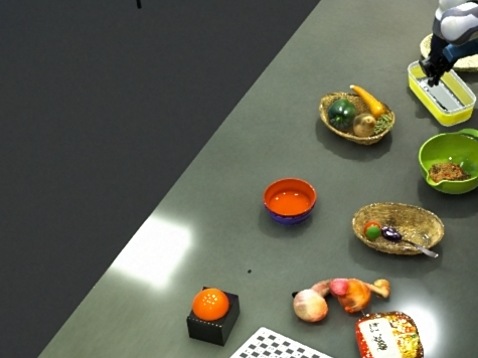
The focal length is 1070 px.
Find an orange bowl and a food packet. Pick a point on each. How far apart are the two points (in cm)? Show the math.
Orange bowl: at (295, 202), depth ~ 289.8 cm
Food packet: at (394, 333), depth ~ 254.7 cm
Difference in the image plane ~ 38.1 cm
Depth difference = 289.8 - 254.7 = 35.1 cm
Total distance = sqrt(difference in the image plane**2 + depth difference**2) = sqrt(38.1**2 + 35.1**2) = 51.8 cm
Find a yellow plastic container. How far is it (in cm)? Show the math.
Position in the image: (454, 94)
Edge pixels: (424, 104), (457, 75)
Span in the image = sqrt((457 - 424)**2 + (104 - 75)**2) = 44 px
True span ~ 12.8 cm
Depth = focal length * true span / span in the image = 1070 * 12.8 / 44 = 311.3 cm
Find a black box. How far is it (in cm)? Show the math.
Position in the image: (219, 320)
Edge pixels: (205, 341), (220, 290)
Span in the image = sqrt((220 - 205)**2 + (341 - 290)**2) = 53 px
True span ~ 13.5 cm
Depth = focal length * true span / span in the image = 1070 * 13.5 / 53 = 272.5 cm
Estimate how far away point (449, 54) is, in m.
2.905
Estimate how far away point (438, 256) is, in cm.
274.7
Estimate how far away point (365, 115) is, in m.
3.016
